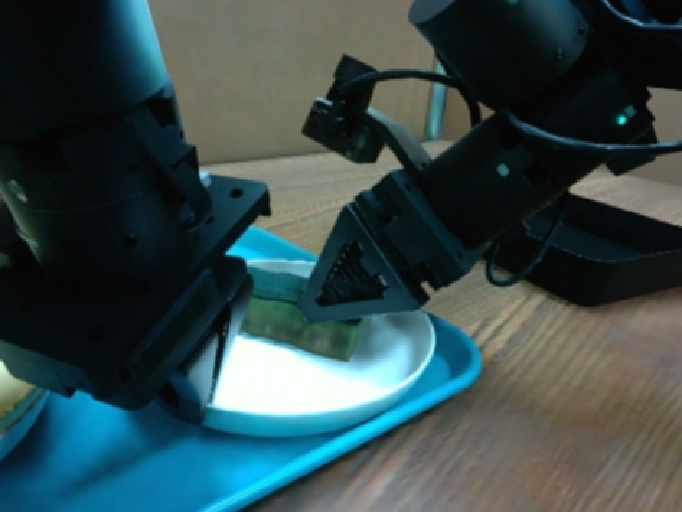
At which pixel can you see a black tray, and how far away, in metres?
(600, 245), 0.585 metres

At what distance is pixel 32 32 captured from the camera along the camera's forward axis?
0.413ft

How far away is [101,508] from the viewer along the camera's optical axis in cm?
21.7

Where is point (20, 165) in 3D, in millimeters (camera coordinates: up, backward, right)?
(24, -145, -84)

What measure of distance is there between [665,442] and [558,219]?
0.129 metres

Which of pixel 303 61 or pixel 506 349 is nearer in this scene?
pixel 506 349

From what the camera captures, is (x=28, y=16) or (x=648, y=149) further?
(x=648, y=149)

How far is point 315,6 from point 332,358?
734 mm

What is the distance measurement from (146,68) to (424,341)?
23.3cm

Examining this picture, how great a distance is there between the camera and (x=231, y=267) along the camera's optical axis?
210mm

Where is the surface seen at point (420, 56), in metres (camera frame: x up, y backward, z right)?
(0.408, -1.136, 0.163)

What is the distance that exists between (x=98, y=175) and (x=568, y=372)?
30.6 centimetres

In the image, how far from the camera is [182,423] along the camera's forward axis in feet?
0.882

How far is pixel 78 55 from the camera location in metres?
0.133

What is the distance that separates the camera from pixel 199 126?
2.632ft

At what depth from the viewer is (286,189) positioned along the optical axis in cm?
73.1

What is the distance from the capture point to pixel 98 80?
13.9cm

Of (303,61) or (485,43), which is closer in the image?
(485,43)
